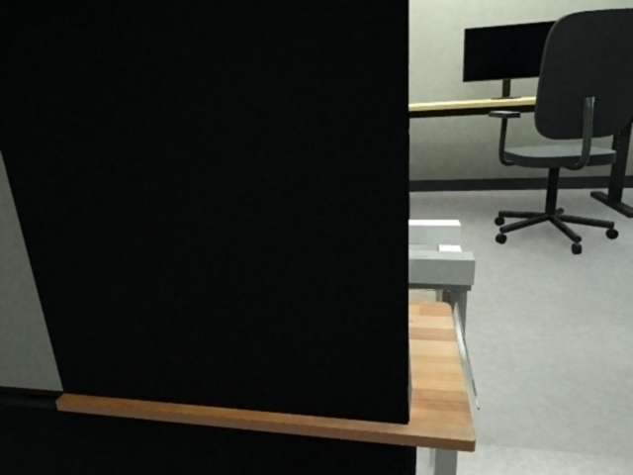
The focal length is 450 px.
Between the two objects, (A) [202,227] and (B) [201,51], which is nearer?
(B) [201,51]

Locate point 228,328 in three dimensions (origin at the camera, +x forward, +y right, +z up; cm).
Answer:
(38.5, -7.5, -7.7)

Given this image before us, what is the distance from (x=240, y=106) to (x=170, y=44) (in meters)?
0.066

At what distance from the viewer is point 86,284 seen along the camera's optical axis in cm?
40.3

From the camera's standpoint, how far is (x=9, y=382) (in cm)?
46.4

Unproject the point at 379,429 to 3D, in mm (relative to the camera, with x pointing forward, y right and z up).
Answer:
(374, 52, -160)

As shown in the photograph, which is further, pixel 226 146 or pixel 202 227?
pixel 202 227

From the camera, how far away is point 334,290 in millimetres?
354

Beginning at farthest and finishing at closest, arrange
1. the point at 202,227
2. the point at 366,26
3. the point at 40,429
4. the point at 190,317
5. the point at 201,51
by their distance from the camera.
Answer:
1. the point at 40,429
2. the point at 190,317
3. the point at 202,227
4. the point at 201,51
5. the point at 366,26

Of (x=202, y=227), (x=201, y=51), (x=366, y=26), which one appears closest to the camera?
(x=366, y=26)

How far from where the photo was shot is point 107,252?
388 millimetres

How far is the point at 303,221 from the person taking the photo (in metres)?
0.343

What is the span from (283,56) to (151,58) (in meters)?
0.100

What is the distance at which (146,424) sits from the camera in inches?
16.88

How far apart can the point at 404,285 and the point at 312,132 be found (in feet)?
0.436

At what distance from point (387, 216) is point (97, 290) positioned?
26.6cm

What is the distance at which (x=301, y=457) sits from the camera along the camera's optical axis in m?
0.405

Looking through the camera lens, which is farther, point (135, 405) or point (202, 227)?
point (135, 405)

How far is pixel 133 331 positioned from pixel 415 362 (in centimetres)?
27.8

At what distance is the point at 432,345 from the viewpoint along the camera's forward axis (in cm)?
49.3

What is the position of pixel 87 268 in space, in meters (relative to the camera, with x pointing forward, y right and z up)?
(0.397, -0.202, -0.027)

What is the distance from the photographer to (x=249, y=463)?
41.9cm

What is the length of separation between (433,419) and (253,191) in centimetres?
24.3
